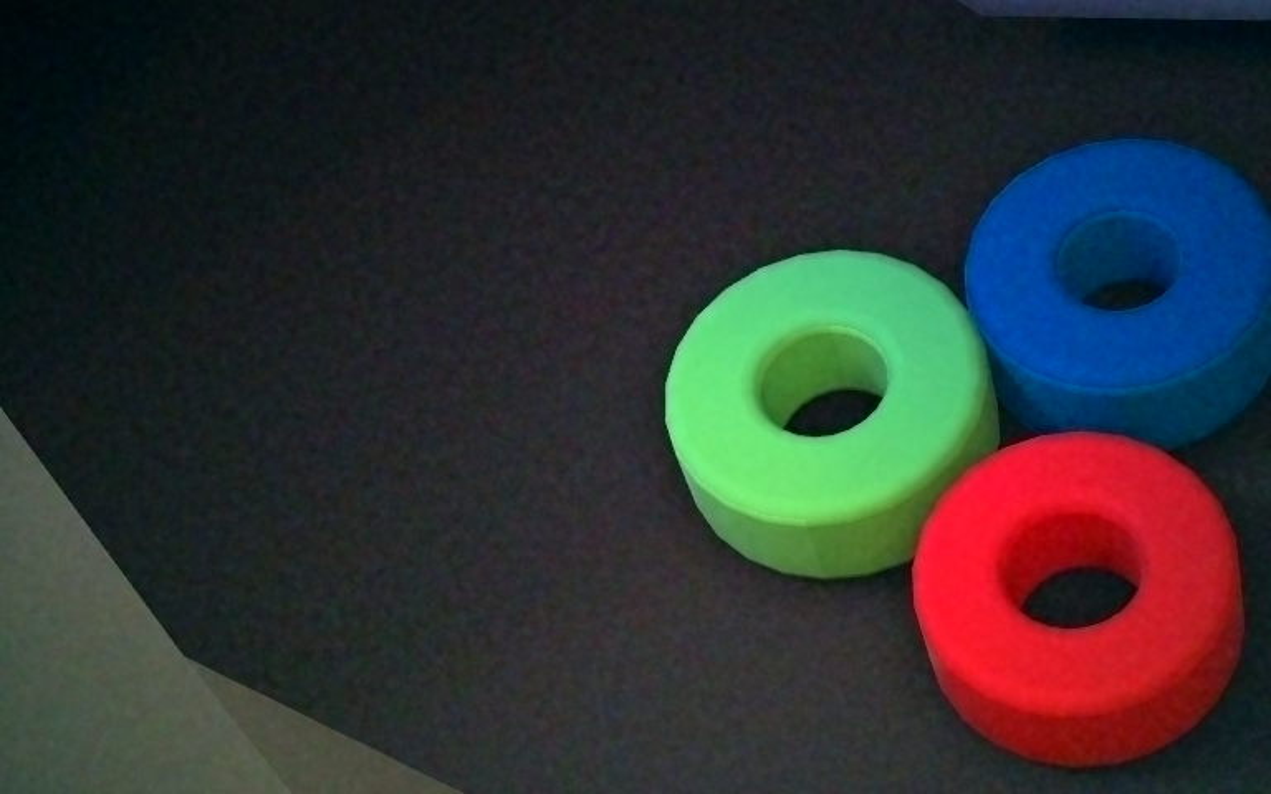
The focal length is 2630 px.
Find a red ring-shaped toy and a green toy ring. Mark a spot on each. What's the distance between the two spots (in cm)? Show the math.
Red ring-shaped toy: at (1048, 483), depth ≈ 28.7 cm
Green toy ring: at (833, 485), depth ≈ 29.4 cm
Gap across the image ≈ 2.3 cm
Depth gap = 29.4 - 28.7 = 0.7 cm
Distance = √(gap across the image² + depth gap²) = √(2.3² + 0.7²) = 2.4 cm
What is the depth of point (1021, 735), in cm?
28.1
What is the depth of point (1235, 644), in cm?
28.2
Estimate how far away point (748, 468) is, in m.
0.298
